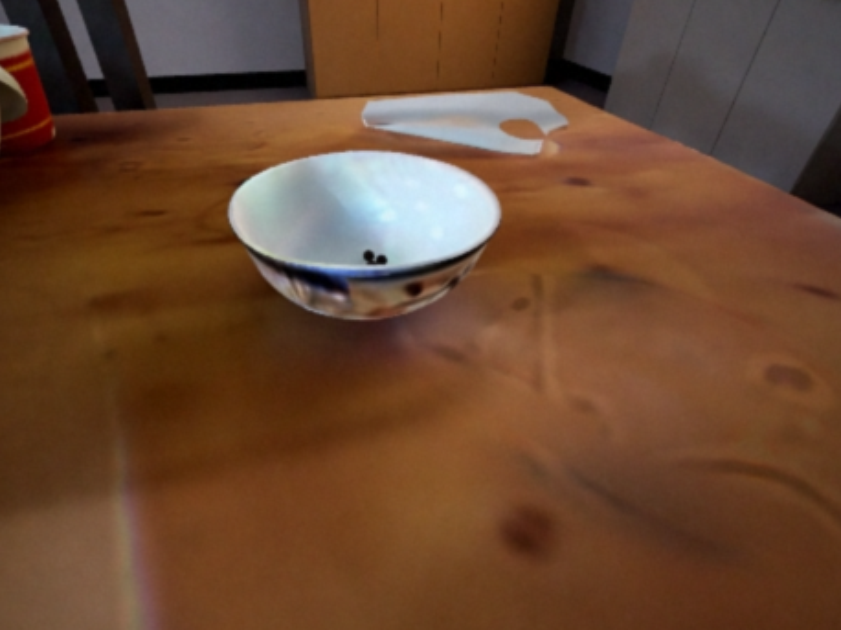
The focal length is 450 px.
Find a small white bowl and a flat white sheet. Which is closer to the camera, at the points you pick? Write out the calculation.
Small white bowl: pixel (357, 208), depth ≈ 24.2 cm
Flat white sheet: pixel (476, 112), depth ≈ 44.0 cm
Depths: 24.2 < 44.0
Closer to the camera: small white bowl
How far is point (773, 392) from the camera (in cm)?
16.9
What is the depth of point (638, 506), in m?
0.134
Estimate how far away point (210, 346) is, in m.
0.184
